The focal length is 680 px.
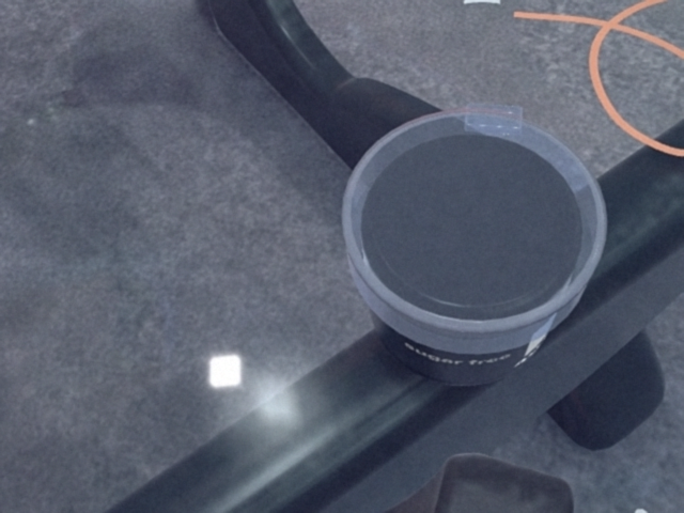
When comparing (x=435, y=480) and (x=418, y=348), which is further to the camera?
(x=418, y=348)

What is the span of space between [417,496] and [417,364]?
0.141 meters

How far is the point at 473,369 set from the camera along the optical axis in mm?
200

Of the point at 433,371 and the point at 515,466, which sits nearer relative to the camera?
the point at 515,466

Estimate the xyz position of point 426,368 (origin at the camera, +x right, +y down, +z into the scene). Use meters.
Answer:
(0.026, 0.034, 0.207)

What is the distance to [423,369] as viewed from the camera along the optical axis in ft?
0.687

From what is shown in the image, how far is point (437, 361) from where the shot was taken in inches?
7.85

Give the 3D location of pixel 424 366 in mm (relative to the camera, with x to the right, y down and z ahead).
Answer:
(25, 33, 207)

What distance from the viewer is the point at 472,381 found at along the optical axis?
210 millimetres

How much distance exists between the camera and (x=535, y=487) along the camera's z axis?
5.5 centimetres

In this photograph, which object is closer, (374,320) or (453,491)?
(453,491)

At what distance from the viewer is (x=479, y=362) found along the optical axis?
0.196 meters

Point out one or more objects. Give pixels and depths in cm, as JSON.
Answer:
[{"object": "small black cup", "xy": [484, 263], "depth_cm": 17.3}]

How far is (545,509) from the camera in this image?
2.12 inches

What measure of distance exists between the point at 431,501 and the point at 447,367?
5.62 inches

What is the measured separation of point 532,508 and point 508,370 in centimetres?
16.0

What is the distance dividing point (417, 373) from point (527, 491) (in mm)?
163

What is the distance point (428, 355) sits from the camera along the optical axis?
19.8 cm
